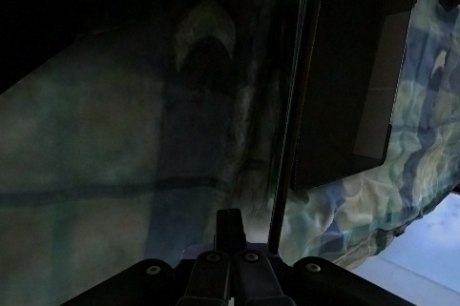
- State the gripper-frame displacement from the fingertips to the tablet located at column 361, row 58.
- 17.2 cm to the right / 9.7 cm up / 25.4 cm forward
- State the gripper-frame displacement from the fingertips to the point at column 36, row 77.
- 11.5 cm to the left / 7.0 cm up / 5.8 cm forward
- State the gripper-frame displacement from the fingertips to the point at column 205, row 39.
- 1.5 cm to the left / 9.8 cm up / 11.4 cm forward
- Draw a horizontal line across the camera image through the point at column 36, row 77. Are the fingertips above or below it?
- below
